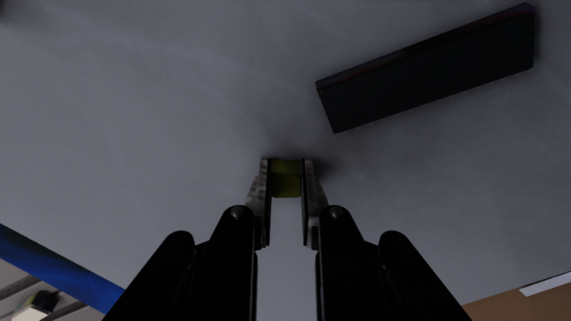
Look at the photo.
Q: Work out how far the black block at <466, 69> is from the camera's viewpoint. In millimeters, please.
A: 128
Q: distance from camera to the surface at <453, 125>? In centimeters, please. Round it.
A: 15
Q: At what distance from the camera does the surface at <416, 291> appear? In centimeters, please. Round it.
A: 10
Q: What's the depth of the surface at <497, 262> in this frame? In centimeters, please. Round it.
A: 22
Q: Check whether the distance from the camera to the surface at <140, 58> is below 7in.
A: yes
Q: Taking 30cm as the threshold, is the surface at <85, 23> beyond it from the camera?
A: no
